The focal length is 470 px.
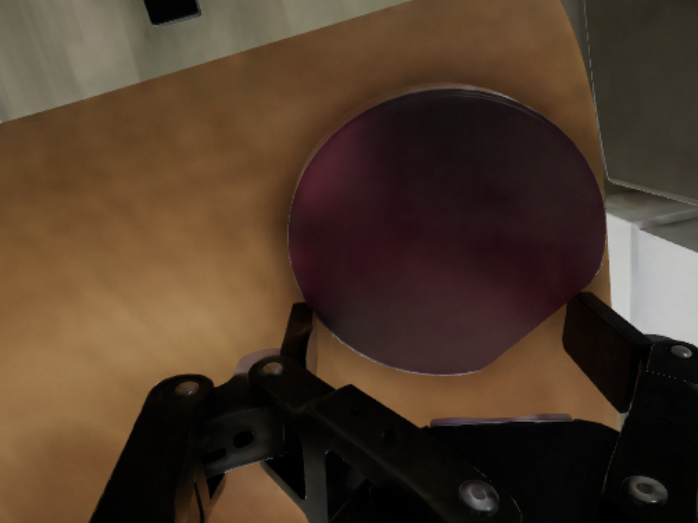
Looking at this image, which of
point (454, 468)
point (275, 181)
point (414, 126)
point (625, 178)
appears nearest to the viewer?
point (454, 468)

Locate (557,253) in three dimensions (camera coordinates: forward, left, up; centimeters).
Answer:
(14.0, -6.3, 0.3)

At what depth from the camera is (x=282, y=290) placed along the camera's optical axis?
163 millimetres

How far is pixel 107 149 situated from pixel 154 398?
9.6 cm

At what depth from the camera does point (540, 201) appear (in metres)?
0.13

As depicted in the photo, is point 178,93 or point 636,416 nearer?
point 636,416

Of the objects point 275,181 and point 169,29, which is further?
point 169,29

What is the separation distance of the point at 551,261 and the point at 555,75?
0.06 m

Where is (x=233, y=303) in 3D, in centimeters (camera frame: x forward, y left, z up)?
(16.4, 4.0, -1.4)

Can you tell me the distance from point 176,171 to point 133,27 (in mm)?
646

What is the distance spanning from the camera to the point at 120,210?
6.12 inches

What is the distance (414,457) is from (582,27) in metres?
0.81

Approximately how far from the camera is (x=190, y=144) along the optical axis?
0.15m

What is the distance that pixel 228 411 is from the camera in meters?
0.10

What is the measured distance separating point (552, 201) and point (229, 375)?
0.416 feet

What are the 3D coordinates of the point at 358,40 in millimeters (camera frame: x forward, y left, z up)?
(158, -3, 75)

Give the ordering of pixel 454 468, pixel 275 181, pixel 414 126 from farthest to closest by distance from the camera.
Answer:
pixel 275 181 → pixel 414 126 → pixel 454 468

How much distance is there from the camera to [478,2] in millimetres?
155

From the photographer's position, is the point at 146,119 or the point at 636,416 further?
the point at 146,119

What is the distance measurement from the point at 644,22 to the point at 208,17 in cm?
55.9

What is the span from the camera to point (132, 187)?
155 millimetres

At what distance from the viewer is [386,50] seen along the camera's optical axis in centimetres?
15.5

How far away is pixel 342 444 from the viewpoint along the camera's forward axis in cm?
8.3
